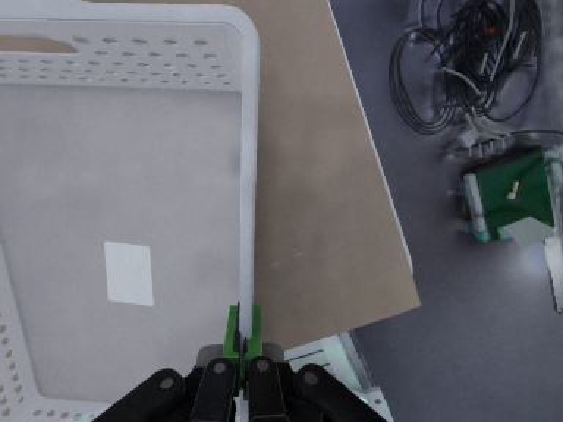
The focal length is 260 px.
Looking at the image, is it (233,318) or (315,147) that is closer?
(233,318)

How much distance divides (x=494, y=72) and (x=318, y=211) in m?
1.161

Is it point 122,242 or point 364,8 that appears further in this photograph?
point 364,8

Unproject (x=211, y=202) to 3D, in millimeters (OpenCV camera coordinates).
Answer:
(-49, -5, 176)

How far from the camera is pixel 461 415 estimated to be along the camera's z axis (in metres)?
1.445

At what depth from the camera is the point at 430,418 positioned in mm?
1453

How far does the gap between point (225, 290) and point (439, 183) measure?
117.0 cm

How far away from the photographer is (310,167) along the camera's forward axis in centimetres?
20.5

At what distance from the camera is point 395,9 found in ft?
3.105

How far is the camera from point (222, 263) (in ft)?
0.617

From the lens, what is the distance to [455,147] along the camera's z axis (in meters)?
1.073

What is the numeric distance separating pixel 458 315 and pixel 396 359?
375 millimetres

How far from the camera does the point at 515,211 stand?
104.0 cm

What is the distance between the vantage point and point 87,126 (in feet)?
0.538

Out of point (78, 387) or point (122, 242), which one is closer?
point (122, 242)

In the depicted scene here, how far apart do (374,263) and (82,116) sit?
0.805ft

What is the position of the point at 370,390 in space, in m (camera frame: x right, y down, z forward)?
(0.146, 0.299, 0.434)
